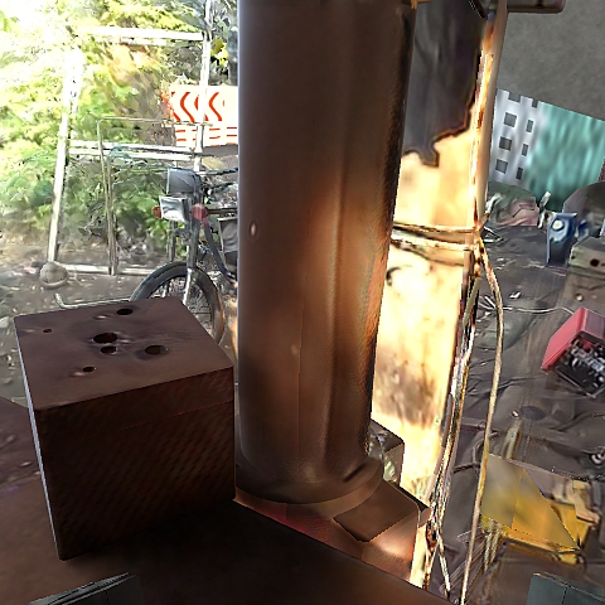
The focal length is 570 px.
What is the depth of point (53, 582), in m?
0.185
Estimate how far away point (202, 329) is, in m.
0.229
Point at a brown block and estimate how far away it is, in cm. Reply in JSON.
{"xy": [117, 372], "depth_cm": 19.4}
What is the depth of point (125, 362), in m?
0.200
